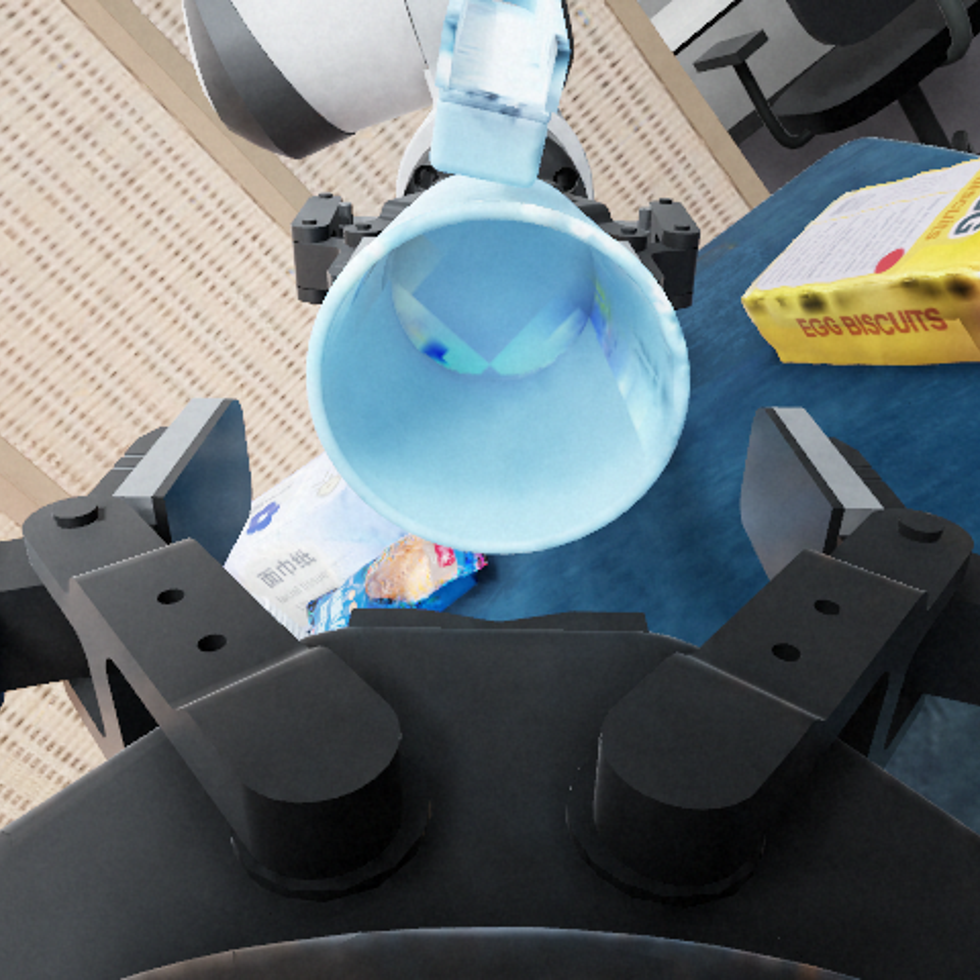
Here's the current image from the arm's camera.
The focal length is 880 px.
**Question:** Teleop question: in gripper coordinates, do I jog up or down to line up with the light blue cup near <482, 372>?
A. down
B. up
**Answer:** A

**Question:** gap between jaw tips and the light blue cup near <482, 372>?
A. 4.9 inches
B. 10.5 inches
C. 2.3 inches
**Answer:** A

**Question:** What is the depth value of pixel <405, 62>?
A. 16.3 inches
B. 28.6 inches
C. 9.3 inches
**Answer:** A

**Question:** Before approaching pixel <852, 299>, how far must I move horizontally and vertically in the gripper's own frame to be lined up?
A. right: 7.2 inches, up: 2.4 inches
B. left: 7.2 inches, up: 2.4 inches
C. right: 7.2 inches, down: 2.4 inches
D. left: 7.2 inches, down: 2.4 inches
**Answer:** C

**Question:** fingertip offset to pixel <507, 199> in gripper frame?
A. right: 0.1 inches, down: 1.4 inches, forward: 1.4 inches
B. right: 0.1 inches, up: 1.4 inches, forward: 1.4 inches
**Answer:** B

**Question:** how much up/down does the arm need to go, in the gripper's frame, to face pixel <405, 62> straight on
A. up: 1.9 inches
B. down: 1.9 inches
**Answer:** A

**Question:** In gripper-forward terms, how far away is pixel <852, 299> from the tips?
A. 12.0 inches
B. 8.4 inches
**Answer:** A

